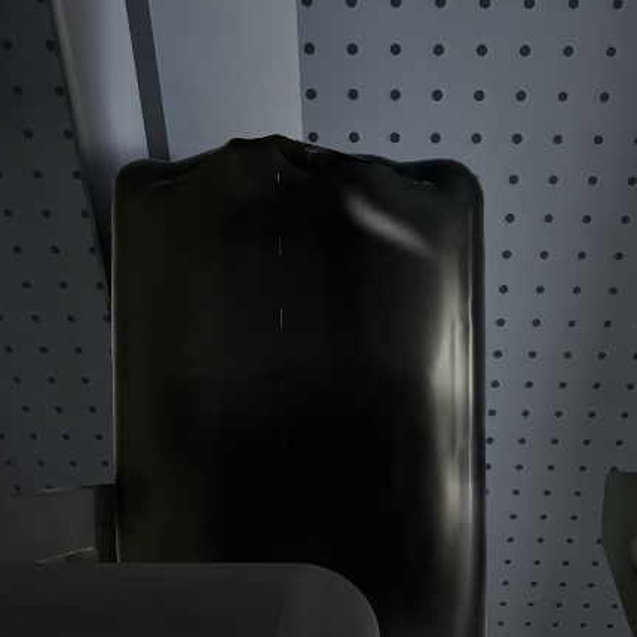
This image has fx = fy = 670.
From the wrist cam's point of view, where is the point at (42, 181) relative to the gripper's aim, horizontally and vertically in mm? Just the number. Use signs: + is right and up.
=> (-218, 68)
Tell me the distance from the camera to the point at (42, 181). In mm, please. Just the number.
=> 426
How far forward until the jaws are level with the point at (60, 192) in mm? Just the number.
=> 326
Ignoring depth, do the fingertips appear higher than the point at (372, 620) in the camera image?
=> yes
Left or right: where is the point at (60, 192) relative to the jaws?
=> left
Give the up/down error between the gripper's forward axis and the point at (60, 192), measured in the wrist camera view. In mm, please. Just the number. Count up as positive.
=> 62
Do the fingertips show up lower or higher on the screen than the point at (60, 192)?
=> lower
